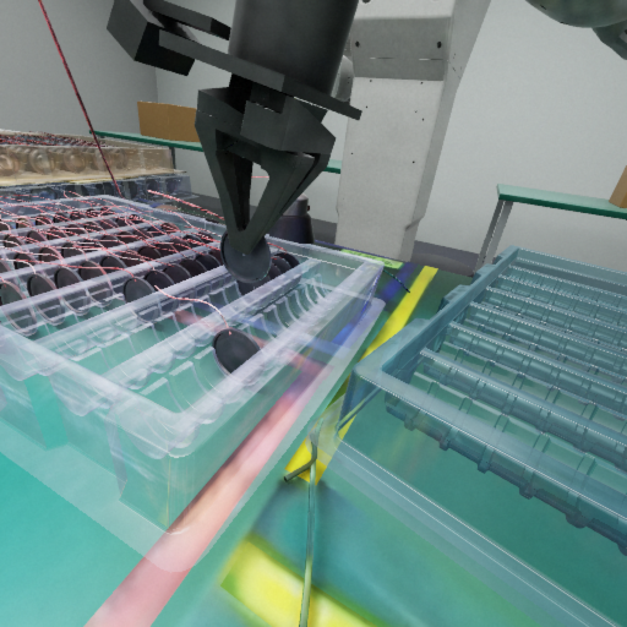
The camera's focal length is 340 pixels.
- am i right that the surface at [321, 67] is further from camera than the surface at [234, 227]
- No.
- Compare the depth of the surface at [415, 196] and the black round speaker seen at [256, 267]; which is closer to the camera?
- The black round speaker seen at [256, 267].
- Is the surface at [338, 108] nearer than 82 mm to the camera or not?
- No.
